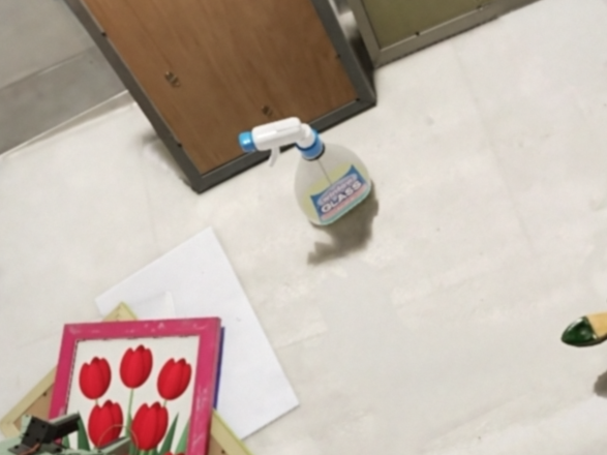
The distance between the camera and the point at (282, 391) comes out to 103.0 centimetres.
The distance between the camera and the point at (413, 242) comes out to 105.7 centimetres.
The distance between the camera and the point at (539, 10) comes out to 113.8 centimetres.
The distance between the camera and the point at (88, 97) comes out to 133.1 centimetres.
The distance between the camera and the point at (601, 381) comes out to 89.7 centimetres.
